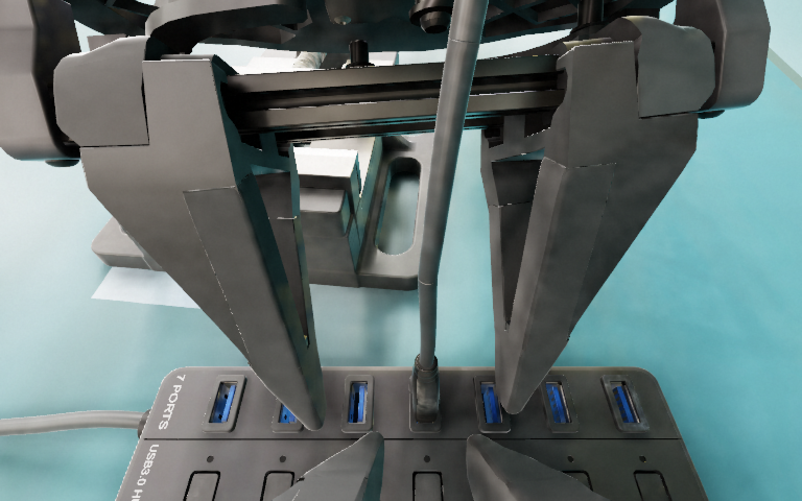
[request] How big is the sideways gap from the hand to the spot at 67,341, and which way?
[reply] Left 5.9 in
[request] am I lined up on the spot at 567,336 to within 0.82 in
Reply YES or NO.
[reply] NO
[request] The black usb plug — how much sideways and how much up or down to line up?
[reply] Right 0.0 in and up 0.4 in
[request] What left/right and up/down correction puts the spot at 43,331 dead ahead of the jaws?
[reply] Left 6.4 in and up 0.1 in
